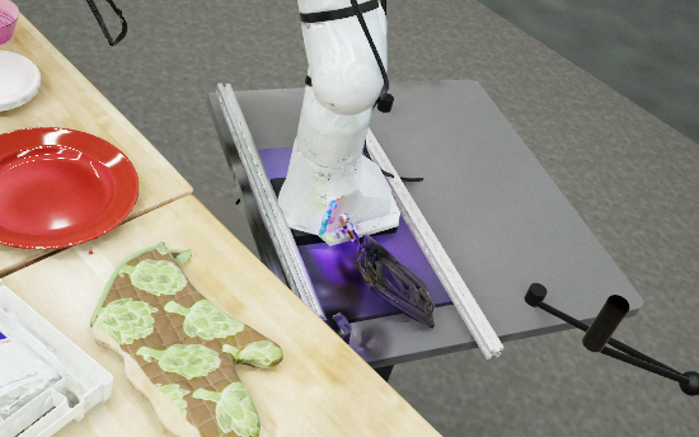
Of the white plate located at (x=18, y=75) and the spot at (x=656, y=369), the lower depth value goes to the spot at (x=656, y=369).
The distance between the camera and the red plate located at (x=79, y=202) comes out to 1.19 m.
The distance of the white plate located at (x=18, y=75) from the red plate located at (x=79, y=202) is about 0.31 m.
